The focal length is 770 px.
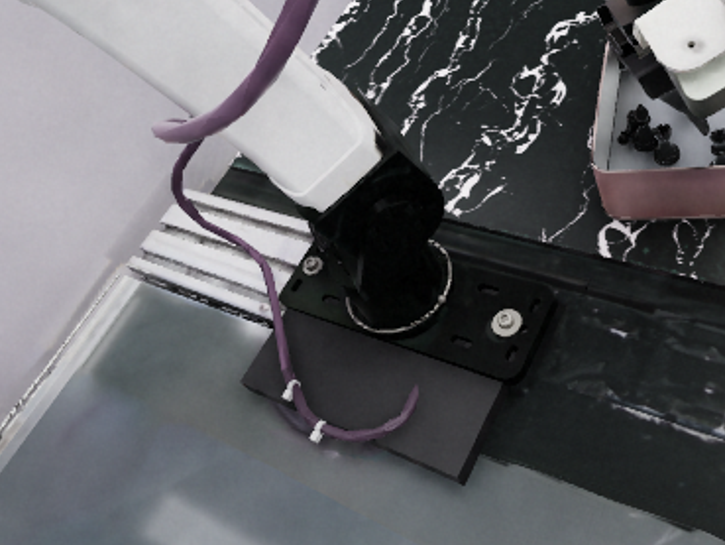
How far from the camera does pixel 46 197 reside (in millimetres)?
637

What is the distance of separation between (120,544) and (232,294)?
0.639ft

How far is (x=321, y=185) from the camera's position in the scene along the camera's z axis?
1.299 feet

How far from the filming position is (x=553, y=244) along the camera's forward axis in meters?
0.523

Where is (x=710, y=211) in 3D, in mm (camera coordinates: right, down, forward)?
(223, -39, 476)

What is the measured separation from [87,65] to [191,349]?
0.245 m

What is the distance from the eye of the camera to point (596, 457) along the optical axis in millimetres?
432

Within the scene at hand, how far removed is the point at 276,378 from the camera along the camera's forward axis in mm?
541

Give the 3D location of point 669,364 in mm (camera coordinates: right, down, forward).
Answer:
(182, 55, 446)

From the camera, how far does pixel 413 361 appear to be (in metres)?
0.502

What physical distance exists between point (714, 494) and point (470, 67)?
0.403 meters

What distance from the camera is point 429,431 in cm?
47.0

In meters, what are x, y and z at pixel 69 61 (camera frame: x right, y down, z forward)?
(-0.230, -0.167, 0.629)

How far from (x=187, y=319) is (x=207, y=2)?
13.69 inches

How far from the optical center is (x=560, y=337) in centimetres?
48.6

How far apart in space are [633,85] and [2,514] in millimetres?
562

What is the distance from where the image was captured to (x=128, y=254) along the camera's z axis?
70.3 cm
